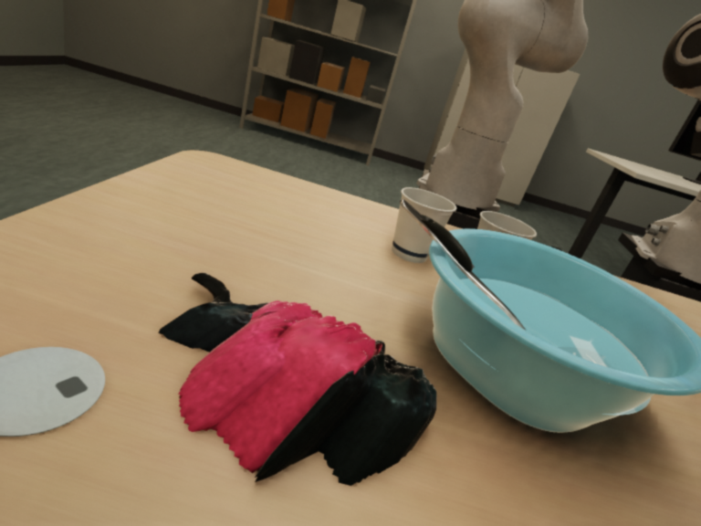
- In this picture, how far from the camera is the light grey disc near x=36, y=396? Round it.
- 28 centimeters
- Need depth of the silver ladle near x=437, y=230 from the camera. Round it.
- 40 centimeters
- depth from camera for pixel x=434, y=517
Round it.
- 28 centimeters
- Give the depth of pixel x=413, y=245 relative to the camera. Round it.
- 61 centimeters
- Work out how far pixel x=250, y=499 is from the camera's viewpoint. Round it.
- 26 centimeters
